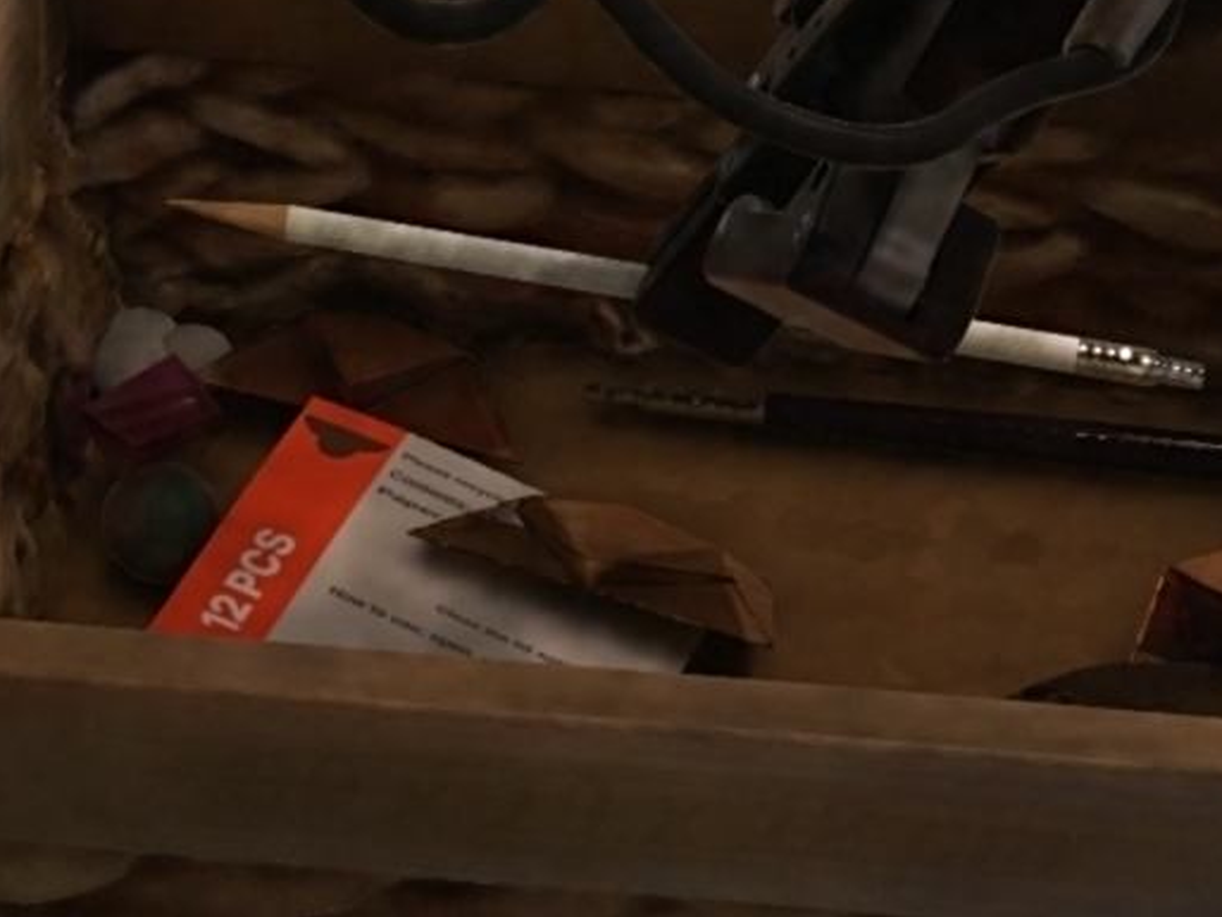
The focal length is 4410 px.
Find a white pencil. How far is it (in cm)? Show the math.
Pixel: (258, 215)
Endpoints: (167, 202), (640, 282)
Span in pixels = √((640 − 167)² + (282 − 202)²) = 480 px
Physical span ≈ 8.0 cm
Distance = focal length × physical span / span in pixels = 4410 × 8.0 / 480 = 73.5 cm
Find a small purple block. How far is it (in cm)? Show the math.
Pixel: (127, 429)
Endpoints: (105, 459), (206, 392)
Span in pixels = √((206 − 105)² + (459 − 392)²) = 121 px
Physical span ≈ 2.3 cm
Distance = focal length × physical span / span in pixels = 4410 × 2.3 / 121 = 83.8 cm
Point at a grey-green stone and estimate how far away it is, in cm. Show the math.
Pixel: (158, 546)
Endpoints: (123, 566), (191, 469)
Span in pixels = √((191 − 123)² + (566 − 469)²) = 118 px
Physical span ≈ 2.2 cm
Distance = focal length × physical span / span in pixels = 4410 × 2.2 / 118 = 82.2 cm
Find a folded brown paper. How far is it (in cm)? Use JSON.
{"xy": [363, 360], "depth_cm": 83.4}
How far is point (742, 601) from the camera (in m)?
0.808
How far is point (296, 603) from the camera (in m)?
0.801
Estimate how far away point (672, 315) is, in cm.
71.8
